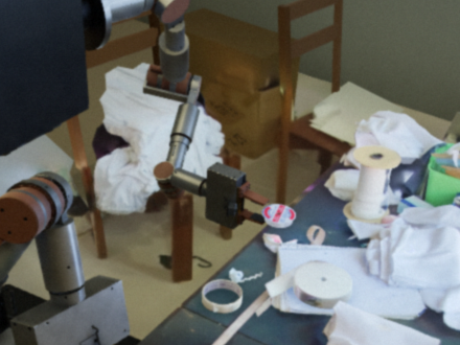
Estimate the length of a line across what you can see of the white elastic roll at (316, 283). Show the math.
Real size ≈ 15.1 cm
Edges: (280, 275), (352, 291)
Size in the image = sqrt((352 - 280)^2 + (291 - 275)^2) = 74 px
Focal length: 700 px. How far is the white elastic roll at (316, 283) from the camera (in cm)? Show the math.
Depth = focal length * real size / size in the image = 700 * 15.1 / 74 = 142.8 cm
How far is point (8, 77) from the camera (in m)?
1.239
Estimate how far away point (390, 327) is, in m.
1.344
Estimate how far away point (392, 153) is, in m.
1.689
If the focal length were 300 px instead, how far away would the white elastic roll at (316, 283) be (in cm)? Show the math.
Depth = focal length * real size / size in the image = 300 * 15.1 / 74 = 61.2 cm
